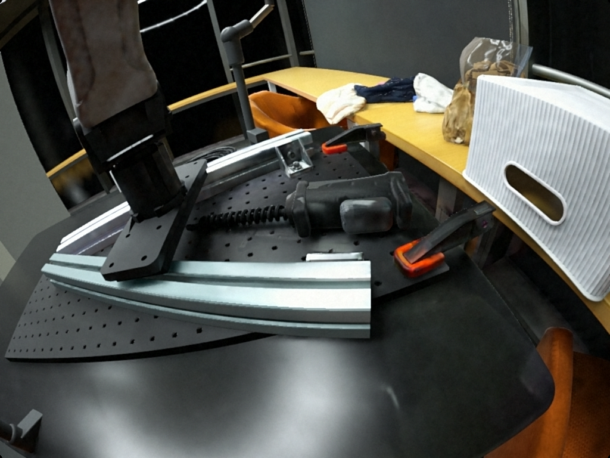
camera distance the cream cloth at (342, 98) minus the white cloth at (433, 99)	10.6 cm
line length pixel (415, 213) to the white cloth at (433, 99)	52.7 cm
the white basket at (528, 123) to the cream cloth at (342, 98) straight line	59.7 cm
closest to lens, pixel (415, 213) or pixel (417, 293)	pixel (417, 293)
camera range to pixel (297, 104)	130.2 cm
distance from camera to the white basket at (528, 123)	19.8 cm
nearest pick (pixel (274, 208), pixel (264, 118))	pixel (274, 208)
